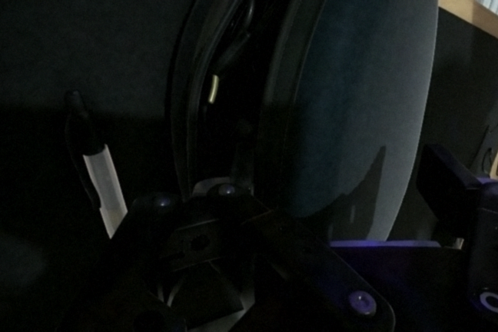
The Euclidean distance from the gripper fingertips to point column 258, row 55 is 5.6 centimetres.
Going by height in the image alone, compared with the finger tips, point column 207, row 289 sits lower.
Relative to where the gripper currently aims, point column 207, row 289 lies 7.2 centimetres left and 12.3 centimetres down.
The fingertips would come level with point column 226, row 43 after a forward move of 3.9 centimetres.
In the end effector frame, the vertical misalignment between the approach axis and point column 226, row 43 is 4.2 centimetres up.
